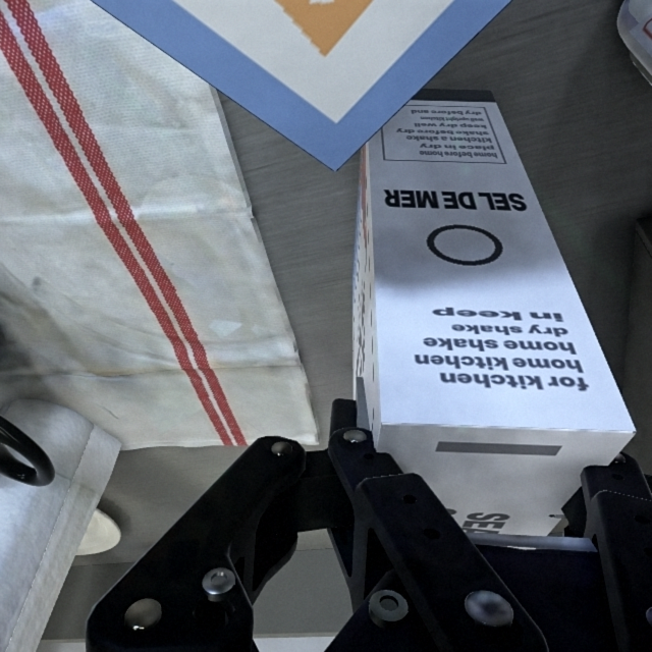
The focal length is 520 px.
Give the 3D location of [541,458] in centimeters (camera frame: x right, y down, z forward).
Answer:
(4.7, 2.9, 11.2)

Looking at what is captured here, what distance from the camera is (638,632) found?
2.67 inches

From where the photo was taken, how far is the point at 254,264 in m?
0.325

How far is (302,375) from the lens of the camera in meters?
0.408

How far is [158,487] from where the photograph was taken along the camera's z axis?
0.581 metres

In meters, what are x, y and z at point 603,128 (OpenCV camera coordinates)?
(0.136, -0.096, 0.253)

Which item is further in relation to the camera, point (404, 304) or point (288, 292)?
point (288, 292)

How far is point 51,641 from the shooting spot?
74.7 cm

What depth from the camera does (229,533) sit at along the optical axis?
8.7 centimetres

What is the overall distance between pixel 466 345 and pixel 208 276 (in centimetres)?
24.6

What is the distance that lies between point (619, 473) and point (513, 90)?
0.194 metres

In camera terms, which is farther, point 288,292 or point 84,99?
point 288,292

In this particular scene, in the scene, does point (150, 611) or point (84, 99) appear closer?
point (150, 611)

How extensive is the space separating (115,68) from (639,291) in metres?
0.311

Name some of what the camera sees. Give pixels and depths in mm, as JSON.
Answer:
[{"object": "black handle", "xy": [35, 477], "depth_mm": 324}]

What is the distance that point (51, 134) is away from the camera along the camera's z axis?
26.6cm

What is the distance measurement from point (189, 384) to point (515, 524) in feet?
1.078

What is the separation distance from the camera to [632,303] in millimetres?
331
